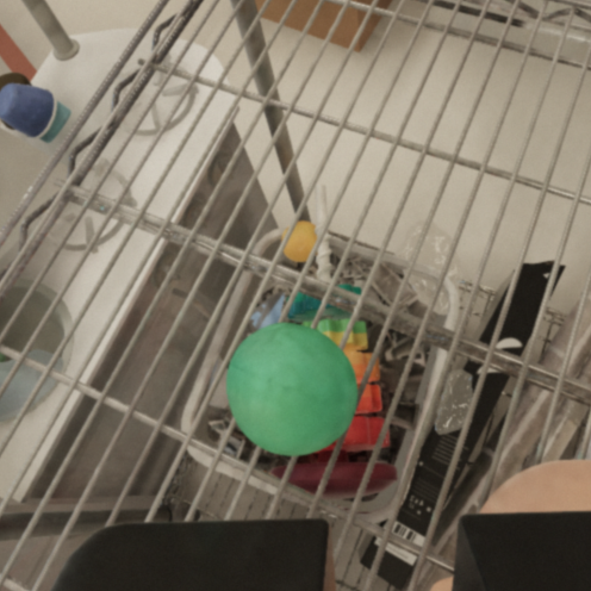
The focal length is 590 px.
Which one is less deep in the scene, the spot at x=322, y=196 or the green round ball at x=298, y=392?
The green round ball at x=298, y=392 sits closer.
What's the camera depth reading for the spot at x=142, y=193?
The depth is 71.9 cm.
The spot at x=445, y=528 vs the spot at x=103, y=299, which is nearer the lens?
The spot at x=103, y=299, it seems.
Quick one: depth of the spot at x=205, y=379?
Roughly 82.6 cm.
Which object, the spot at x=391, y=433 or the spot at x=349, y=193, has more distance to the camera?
The spot at x=349, y=193, it's more distant.
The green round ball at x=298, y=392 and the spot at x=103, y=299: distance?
45.9 cm
